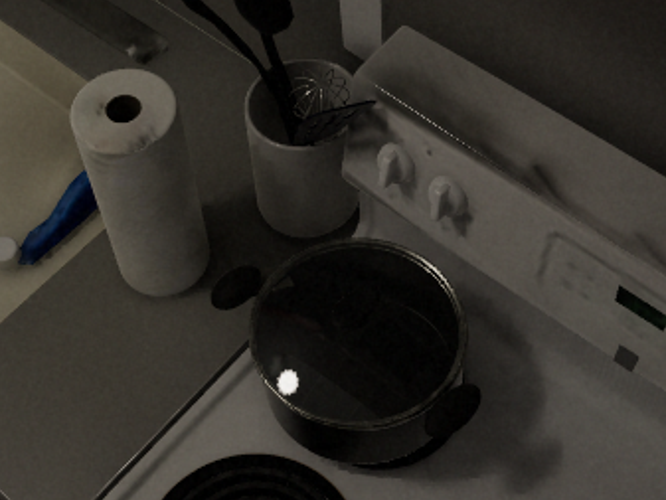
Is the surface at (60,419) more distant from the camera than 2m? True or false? False
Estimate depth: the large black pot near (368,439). 1.37m
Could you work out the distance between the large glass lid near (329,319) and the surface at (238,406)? 0.19m
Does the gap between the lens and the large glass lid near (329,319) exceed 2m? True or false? False
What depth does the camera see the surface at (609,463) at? 1.44m
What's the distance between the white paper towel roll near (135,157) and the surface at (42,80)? 0.59m
